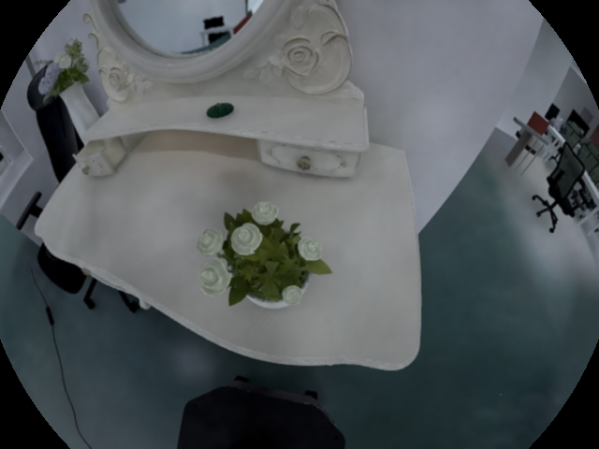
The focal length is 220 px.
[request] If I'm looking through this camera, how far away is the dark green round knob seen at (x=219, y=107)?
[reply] About 13.5 inches.
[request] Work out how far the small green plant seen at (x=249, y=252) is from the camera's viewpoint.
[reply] About 6.7 inches.
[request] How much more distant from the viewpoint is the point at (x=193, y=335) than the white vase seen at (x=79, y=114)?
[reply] About 20.8 inches.
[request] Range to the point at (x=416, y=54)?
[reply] About 11.8 inches.
